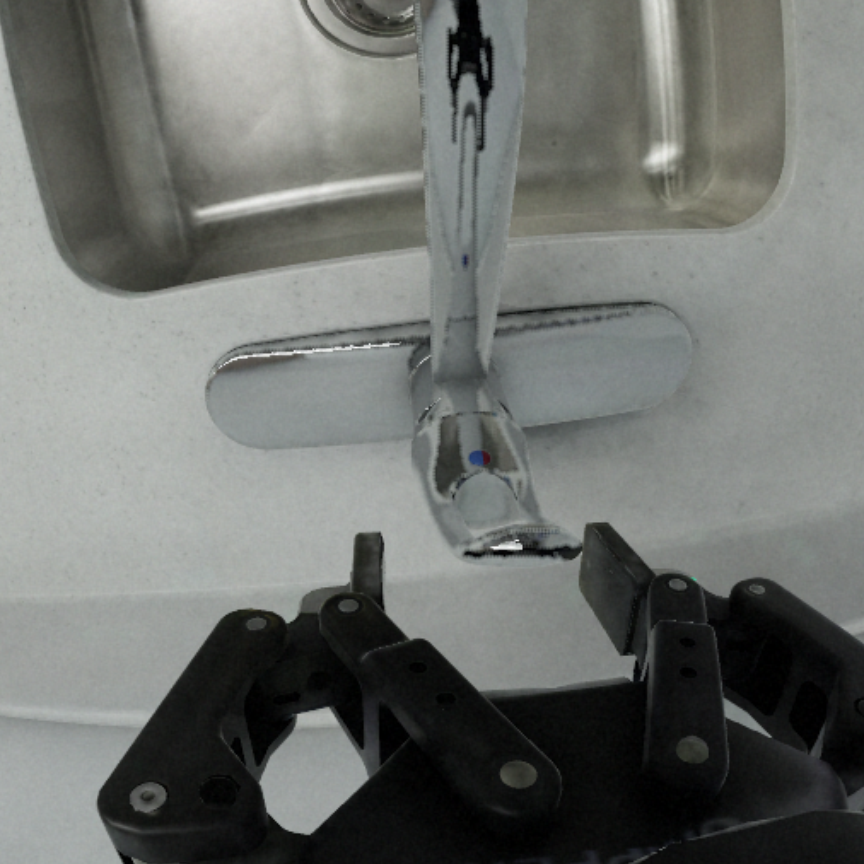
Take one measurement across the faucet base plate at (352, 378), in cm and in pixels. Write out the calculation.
Actual size ≈ 10.4 cm
Opposite edges: (204, 400), (407, 381)
Size in the image = √((407 − 204)² + (400 − 381)²) = 204 px
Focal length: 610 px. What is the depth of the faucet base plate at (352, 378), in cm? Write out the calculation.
Depth = focal length × actual size / size in the image = 610 × 10.4 / 204 = 31.1 cm
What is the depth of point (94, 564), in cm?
38.2
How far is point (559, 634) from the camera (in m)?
0.321
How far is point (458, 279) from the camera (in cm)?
18.3
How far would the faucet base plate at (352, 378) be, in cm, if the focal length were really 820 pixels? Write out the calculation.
Depth = focal length × actual size / size in the image = 820 × 10.4 / 204 = 41.8 cm
